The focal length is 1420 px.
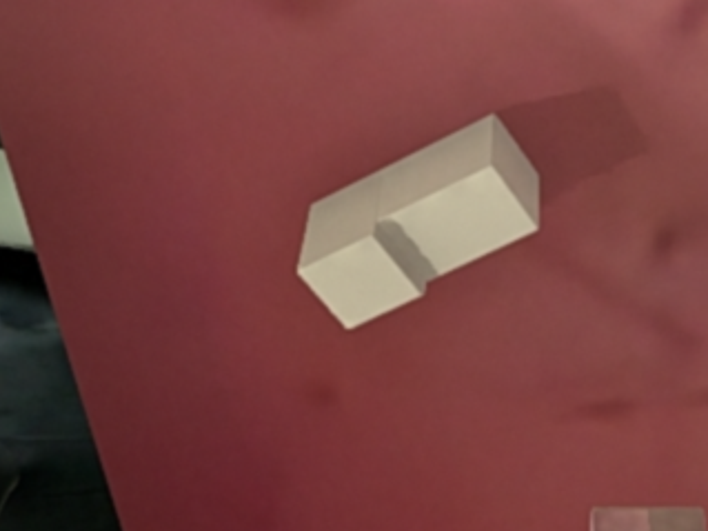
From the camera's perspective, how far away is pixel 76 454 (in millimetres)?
1151

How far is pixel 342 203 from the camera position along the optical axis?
6.12 inches

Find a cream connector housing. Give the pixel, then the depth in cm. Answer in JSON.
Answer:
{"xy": [407, 223], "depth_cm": 14.8}

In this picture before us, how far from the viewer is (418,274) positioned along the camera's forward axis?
152 mm

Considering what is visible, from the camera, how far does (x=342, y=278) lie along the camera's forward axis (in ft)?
0.495

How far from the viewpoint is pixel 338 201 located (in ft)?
0.513

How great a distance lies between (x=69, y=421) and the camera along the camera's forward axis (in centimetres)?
113.2
